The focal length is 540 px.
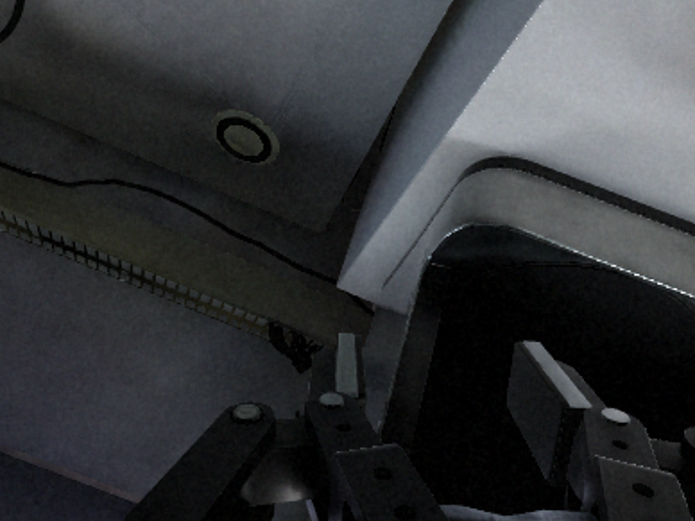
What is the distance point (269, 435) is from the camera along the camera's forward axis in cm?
11.1

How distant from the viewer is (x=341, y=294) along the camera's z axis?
673 millimetres

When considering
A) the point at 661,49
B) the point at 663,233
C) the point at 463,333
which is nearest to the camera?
the point at 661,49

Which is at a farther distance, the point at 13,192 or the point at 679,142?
the point at 13,192

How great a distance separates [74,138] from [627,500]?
0.71 m

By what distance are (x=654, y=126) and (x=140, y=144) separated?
0.52 metres

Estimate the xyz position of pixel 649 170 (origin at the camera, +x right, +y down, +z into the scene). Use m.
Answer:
(0.155, -0.046, 0.293)

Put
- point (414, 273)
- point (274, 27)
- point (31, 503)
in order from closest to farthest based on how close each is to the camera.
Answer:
point (414, 273)
point (274, 27)
point (31, 503)

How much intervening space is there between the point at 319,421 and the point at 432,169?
24.4 centimetres

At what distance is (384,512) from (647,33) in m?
0.23

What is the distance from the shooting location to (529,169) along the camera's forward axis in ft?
0.99

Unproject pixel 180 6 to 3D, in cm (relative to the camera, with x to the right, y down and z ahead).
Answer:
(-14.0, -21.2, 44.2)

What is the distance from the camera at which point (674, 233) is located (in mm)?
304

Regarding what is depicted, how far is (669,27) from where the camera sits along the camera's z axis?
0.758ft

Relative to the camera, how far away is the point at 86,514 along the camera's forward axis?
0.47 m

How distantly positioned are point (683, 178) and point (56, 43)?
539 millimetres

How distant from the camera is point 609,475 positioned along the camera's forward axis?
95 millimetres

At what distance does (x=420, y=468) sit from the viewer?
1.182 feet

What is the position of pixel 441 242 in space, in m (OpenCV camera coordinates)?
(0.052, -0.010, 0.307)

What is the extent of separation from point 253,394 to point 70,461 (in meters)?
0.19

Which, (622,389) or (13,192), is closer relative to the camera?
(622,389)

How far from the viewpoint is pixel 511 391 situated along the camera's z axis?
0.533ft

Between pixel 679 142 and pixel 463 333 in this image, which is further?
pixel 463 333
